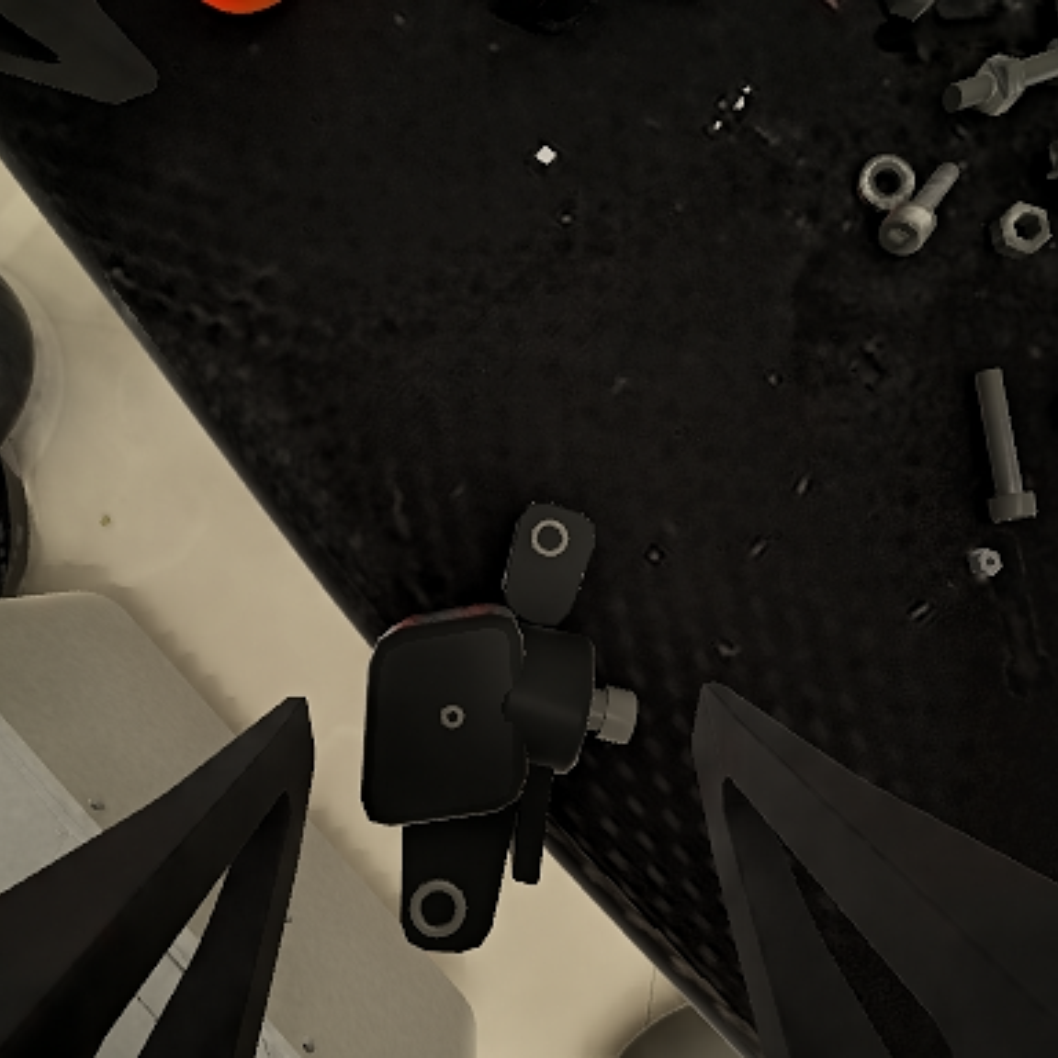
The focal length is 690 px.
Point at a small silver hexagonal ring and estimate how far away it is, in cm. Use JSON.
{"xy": [1029, 213], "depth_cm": 15.1}
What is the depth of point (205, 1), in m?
0.147
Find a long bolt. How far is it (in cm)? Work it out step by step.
Location: (1007, 461)
Endpoints: (985, 372), (1015, 520)
Apparent size = √((1015 - 985)² + (520 - 372)²) = 151 px
Physical size ≈ 3.3 cm
Distance from the camera = focal length · physical size / apparent size = 690 · 3.3 / 151 = 15.1 cm
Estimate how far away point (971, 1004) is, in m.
0.052
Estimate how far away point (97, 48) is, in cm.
11.6
